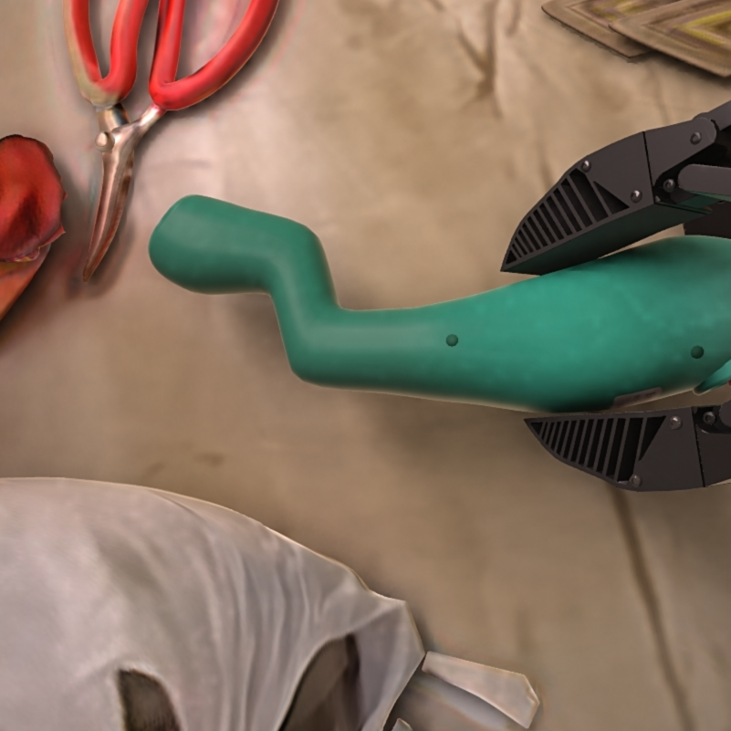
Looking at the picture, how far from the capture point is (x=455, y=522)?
0.985ft

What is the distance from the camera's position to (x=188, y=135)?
0.342m

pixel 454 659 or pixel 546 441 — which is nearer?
pixel 546 441

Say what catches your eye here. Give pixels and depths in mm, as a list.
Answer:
- green electric cutter (725, 298): 233 mm

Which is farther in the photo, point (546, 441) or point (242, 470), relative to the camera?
point (242, 470)

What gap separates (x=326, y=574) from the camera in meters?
0.276

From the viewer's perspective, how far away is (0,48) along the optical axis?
370 millimetres

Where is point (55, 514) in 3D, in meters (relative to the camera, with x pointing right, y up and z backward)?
(-0.106, -0.051, -0.247)

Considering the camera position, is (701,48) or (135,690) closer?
(135,690)

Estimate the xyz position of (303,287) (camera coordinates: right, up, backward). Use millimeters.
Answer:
(-23, 28, -267)

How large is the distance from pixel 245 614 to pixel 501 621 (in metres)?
0.115

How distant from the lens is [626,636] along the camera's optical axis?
28.3 cm

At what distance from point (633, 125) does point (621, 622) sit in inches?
7.69

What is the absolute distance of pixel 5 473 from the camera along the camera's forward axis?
345 mm

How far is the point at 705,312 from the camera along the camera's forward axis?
0.762 feet

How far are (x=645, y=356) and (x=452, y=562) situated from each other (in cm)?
11.8

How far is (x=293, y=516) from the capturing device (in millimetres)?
314

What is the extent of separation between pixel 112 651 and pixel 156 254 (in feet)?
0.479
